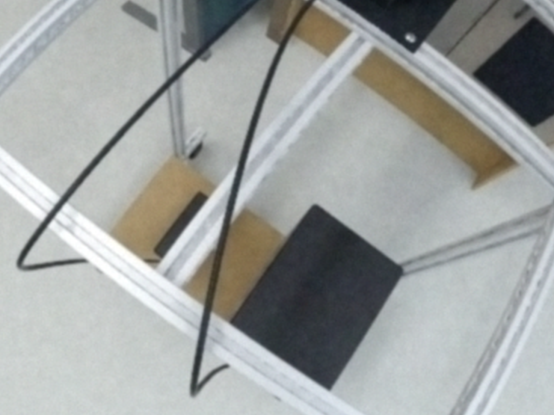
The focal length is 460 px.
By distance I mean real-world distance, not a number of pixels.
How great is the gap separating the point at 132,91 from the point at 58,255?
1.318 feet

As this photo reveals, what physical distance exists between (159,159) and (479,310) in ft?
2.669

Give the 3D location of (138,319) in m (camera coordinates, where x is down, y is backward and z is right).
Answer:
(0.218, -0.869, -0.282)

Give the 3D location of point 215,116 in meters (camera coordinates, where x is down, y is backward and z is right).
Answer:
(-0.205, -1.013, -0.140)

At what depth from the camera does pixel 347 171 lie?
1027 mm

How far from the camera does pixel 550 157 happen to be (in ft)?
1.067

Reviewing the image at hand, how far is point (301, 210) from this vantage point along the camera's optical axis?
98.4 centimetres

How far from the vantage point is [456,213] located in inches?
41.20

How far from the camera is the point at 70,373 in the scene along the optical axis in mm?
816

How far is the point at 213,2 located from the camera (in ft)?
3.047

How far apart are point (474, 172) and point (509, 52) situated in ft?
1.499

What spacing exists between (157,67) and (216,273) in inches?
35.66

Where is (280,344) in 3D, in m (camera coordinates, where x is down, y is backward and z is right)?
(0.174, -0.560, 0.003)

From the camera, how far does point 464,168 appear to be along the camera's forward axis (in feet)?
3.561

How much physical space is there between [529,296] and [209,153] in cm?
78.2

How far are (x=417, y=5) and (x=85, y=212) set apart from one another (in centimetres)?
79.0

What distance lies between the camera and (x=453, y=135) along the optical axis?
103.7 centimetres

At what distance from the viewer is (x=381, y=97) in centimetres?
109.9
